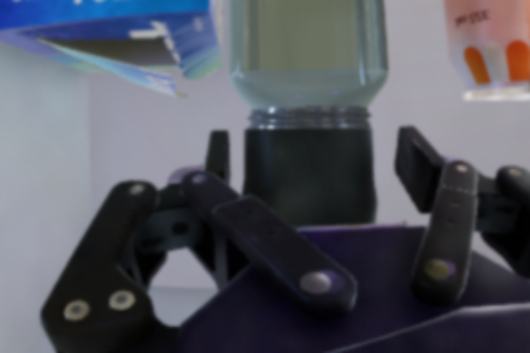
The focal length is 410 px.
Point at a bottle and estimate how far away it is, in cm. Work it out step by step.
Position in the image: (280, 18)
Opposite edges: (228, 17), (384, 17)
Span in the image = 384 - 228 = 156 px
Real span ≈ 5.4 cm
Distance = focal length × real span / span in the image = 410 × 5.4 / 156 = 14.2 cm
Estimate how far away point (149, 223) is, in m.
0.11
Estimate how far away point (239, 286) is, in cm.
8.1
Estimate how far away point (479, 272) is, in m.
0.08
